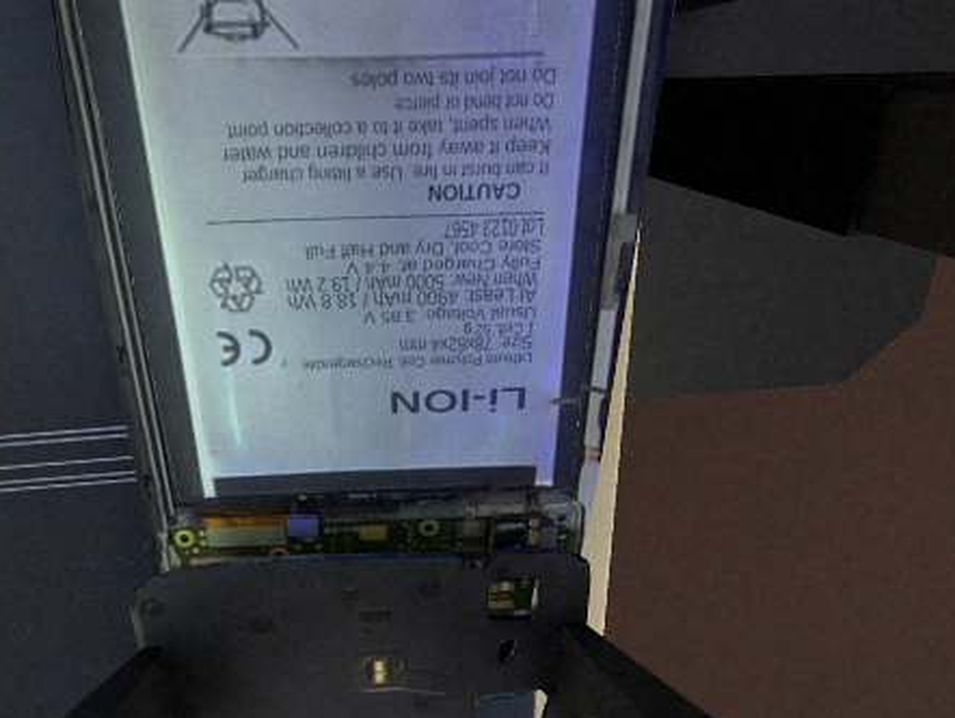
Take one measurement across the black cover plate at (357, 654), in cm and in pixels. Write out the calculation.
Physical span: about 6.1 cm
Edges: (168, 677), (559, 664)
Span in the image = sqrt((559 - 168)^2 + (677 - 664)^2) = 391 px
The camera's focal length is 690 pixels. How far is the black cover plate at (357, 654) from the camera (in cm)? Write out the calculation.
Depth = focal length * physical span / span in the image = 690 * 6.1 / 391 = 10.8 cm
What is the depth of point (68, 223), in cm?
9.6
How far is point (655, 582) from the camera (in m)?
1.093
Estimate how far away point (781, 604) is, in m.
1.129
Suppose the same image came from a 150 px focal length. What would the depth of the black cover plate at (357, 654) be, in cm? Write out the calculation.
Depth = focal length * physical span / span in the image = 150 * 6.1 / 391 = 2.3 cm
